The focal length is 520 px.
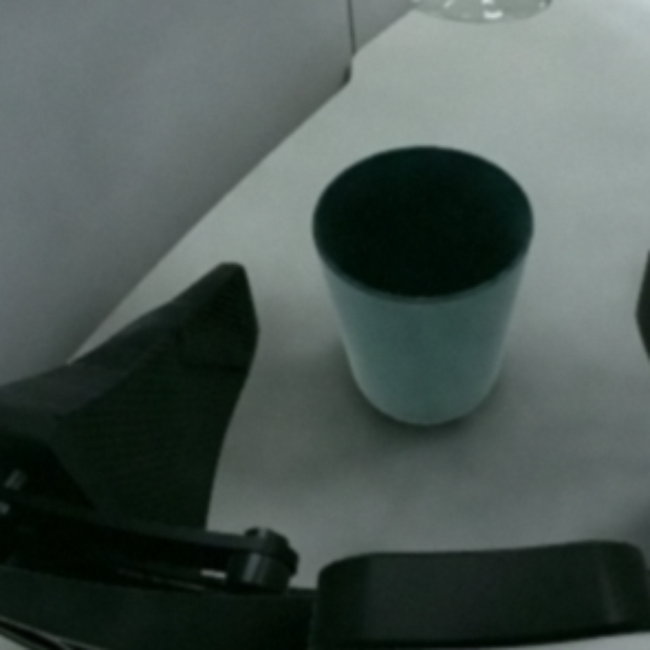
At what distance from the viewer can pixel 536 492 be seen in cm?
20.0

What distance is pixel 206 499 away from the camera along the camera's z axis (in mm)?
103

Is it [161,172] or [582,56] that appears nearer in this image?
[161,172]

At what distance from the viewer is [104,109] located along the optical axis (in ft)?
0.837

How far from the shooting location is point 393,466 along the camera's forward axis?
219mm

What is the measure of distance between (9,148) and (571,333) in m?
0.295

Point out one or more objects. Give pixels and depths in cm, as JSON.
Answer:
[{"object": "teal cup", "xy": [402, 267], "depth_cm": 23.1}]

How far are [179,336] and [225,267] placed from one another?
0.096 feet

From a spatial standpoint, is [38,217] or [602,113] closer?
[38,217]

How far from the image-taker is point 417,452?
8.68 inches

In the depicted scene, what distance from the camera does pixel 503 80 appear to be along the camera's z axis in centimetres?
37.3

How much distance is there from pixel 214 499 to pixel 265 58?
29.3cm

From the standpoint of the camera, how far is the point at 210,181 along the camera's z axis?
35.5 cm

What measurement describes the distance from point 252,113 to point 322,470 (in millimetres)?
261

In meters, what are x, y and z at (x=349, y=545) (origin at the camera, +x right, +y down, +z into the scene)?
(0.007, 0.091, 0.203)

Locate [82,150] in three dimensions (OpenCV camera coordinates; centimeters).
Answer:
(-13.7, -8.8, 25.6)

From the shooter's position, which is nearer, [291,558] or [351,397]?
[291,558]

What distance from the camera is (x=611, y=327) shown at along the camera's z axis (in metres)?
0.235
